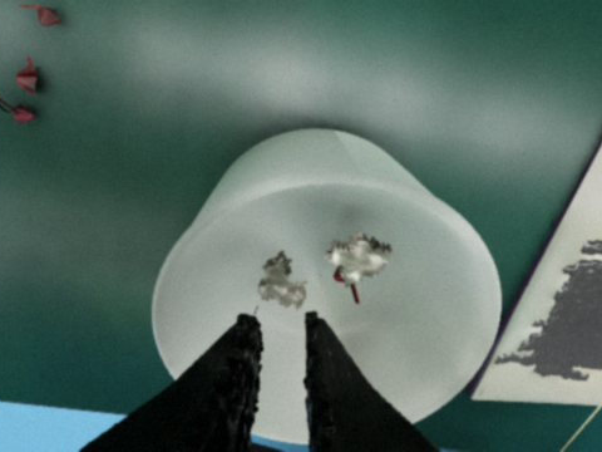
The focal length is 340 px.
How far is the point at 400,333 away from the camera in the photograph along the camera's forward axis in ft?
0.374

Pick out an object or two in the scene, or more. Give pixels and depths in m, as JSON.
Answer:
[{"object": "crumpled scraps", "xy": [353, 255], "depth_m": 0.103}]

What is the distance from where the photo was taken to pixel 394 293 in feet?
0.373

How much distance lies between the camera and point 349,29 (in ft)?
0.368

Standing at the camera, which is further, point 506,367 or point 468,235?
point 506,367

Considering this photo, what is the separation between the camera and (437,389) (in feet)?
0.326

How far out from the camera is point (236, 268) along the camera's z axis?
108 millimetres

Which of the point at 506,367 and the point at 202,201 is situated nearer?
the point at 202,201

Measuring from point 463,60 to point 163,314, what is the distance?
4.80 inches

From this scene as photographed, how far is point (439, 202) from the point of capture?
7.0 cm

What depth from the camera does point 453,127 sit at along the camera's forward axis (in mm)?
126

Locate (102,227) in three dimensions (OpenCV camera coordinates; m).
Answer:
(-0.083, 0.001, 0.144)

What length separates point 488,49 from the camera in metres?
0.115

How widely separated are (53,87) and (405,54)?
12.1 centimetres

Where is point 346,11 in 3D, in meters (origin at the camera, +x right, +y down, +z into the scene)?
(0.015, -0.068, 0.110)

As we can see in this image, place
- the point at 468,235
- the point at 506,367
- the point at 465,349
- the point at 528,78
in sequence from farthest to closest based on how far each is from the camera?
the point at 506,367 > the point at 528,78 > the point at 465,349 > the point at 468,235

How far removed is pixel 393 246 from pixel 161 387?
6.16 inches

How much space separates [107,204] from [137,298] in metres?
0.048
